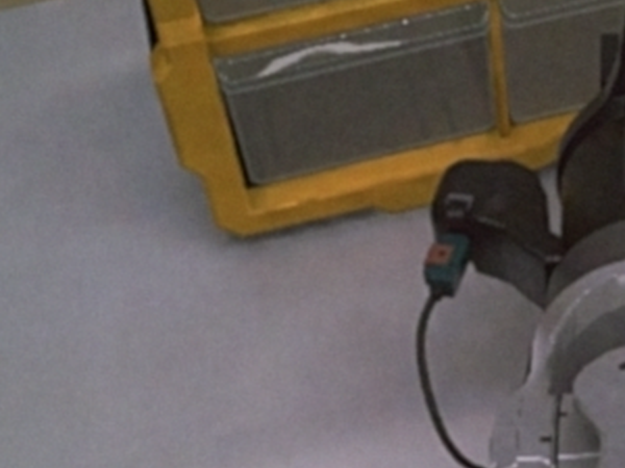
Q: i need the depth for the point at (507, 348)
Roughly is fine. Write numbers in words.
A: Seventy centimetres.
Q: From this vantage point, how far off is the point at (132, 319)? Roughly is fine. Write numbers in words.
A: Seventy-four centimetres.
Q: How far does the point at (7, 327) lie from the point of view of this shot? Roughly is fine. Write numbers in words.
A: Seventy-five centimetres.
Q: How far away does the point at (142, 206) sit from the point where this was shot? Roughly is fine. Write numbers in words.
A: Seventy-nine centimetres.
